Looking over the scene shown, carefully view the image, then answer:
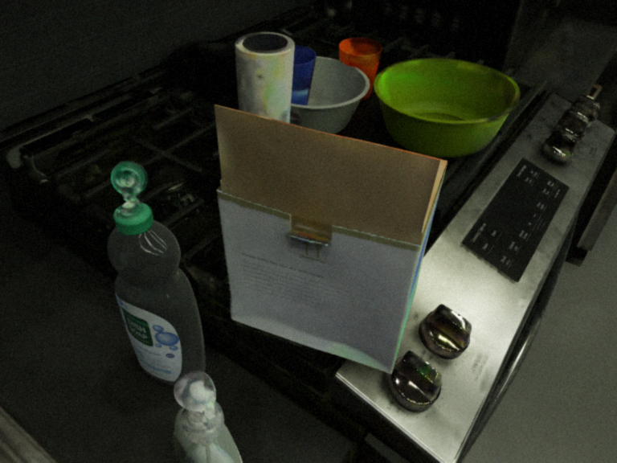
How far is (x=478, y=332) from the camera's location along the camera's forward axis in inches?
21.62

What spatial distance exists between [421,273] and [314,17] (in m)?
0.766

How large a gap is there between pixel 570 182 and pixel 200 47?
24.92 inches

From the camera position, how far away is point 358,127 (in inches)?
30.91

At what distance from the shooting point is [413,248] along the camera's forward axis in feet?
1.133

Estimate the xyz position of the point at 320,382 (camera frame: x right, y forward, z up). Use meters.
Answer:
(0.012, 0.492, -0.145)

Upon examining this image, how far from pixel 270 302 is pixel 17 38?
0.533 m

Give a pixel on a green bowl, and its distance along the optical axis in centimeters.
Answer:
(443,100), 81.3 centimeters

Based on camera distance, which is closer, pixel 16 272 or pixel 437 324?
pixel 437 324

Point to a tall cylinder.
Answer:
[262, 79]

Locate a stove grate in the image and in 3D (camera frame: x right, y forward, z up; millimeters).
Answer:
(100, 219), at (-248, 608, 15)

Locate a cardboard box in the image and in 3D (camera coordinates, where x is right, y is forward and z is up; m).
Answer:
(309, 211), at (0.001, 0.357, 0.014)

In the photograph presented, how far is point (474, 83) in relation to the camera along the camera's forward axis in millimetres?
781

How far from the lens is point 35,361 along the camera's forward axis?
56.5cm

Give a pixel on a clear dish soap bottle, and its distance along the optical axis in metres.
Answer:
[161, 341], 0.489 metres

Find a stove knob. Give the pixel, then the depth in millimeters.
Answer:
(454,336), 506 millimeters

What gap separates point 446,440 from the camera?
1.518ft

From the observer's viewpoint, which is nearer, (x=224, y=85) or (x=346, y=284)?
(x=346, y=284)

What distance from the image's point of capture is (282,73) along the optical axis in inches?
18.36

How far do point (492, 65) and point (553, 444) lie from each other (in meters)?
1.047

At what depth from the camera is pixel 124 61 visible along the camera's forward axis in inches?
32.90

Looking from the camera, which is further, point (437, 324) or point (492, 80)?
point (492, 80)

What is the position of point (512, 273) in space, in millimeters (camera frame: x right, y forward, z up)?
(244, 612, -51)
